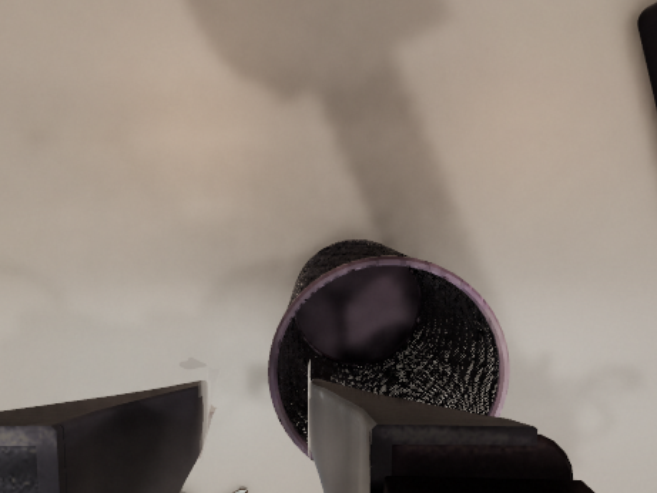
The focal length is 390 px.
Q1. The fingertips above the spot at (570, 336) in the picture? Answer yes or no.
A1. no

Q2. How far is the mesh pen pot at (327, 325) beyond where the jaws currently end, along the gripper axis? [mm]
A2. 113

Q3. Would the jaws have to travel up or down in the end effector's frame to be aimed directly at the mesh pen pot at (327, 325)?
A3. down

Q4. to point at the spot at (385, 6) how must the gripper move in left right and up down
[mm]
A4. 63 right, 179 up

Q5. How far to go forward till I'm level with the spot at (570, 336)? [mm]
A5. 112

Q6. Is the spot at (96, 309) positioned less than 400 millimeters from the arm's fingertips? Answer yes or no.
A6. yes

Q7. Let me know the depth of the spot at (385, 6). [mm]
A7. 224

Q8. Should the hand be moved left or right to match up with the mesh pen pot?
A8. right

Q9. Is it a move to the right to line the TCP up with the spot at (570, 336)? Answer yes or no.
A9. yes

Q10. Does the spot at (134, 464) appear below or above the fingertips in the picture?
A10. below

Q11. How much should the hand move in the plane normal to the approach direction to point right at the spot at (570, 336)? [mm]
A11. 183 right, 18 down

